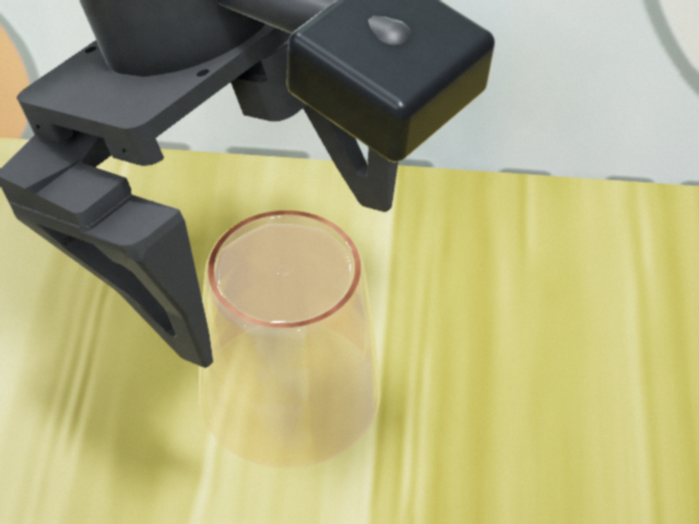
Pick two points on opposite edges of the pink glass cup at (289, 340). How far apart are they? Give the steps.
Actual size: about 9.8 cm
Opposite edges: (289, 210), (289, 468)
Apparent size = 468 - 210 = 258 px
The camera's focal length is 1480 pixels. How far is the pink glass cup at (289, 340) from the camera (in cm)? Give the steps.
Depth = focal length * actual size / apparent size = 1480 * 9.8 / 258 = 56.2 cm
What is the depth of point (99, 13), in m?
0.437
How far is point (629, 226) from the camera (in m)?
0.641
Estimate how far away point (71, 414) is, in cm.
57.7
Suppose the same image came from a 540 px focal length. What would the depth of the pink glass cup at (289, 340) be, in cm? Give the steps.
Depth = focal length * actual size / apparent size = 540 * 9.8 / 258 = 20.5 cm
